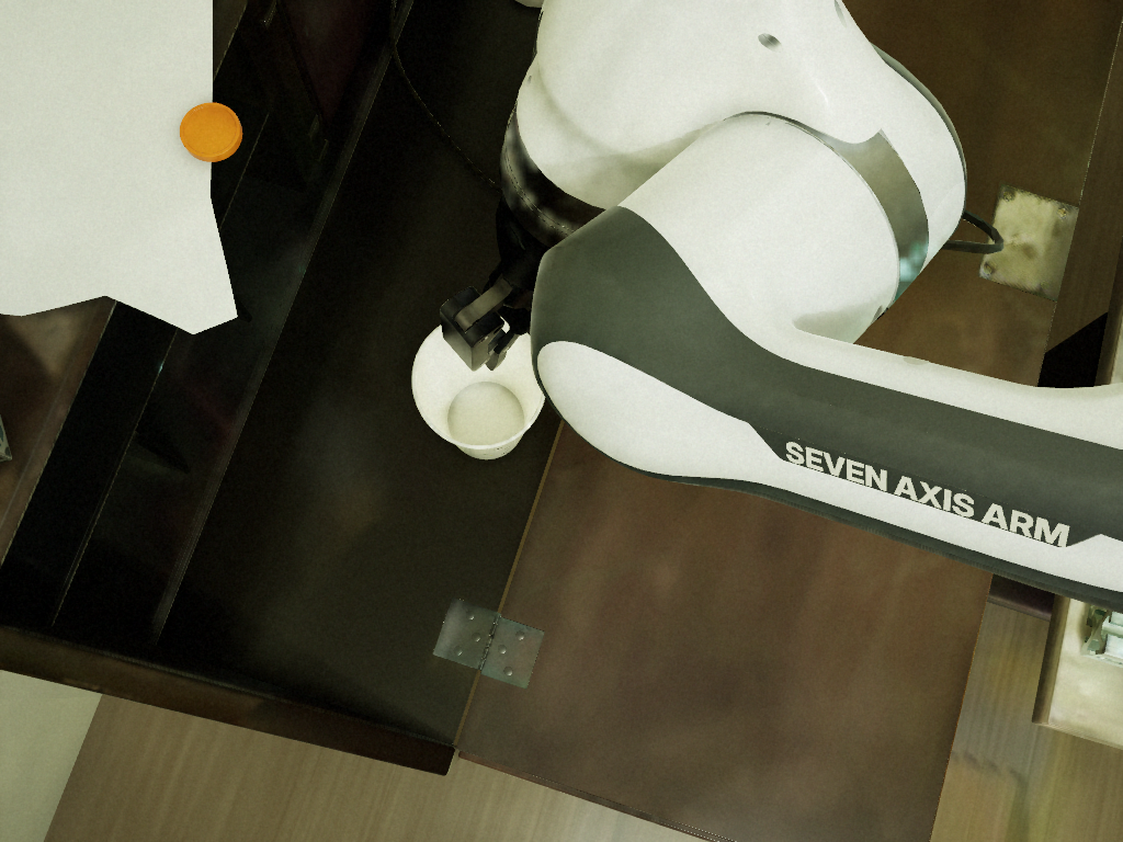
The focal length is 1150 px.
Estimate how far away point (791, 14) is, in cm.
37.6
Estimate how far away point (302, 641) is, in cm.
80.4
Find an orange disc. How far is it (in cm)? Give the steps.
Position in the image: (222, 133)
Endpoints: (183, 145), (237, 118)
Apparent span = √((237 − 183)² + (145 − 118)²) = 60 px
True span ≈ 3.1 cm
Distance = focal length × true span / apparent span = 1150 × 3.1 / 60 = 59.4 cm
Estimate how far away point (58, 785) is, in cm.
151.1
